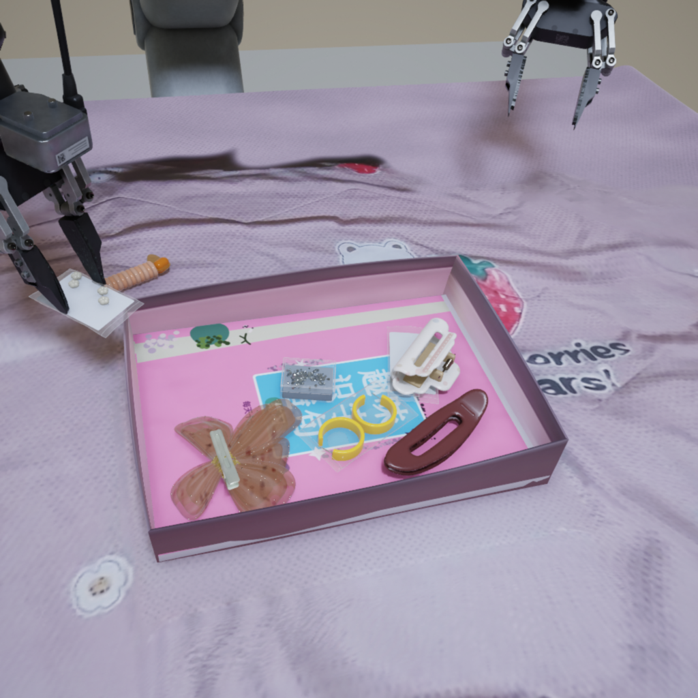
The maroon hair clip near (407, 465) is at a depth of 21.6 in.
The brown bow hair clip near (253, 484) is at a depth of 20.8 in.
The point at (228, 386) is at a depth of 24.2 in.
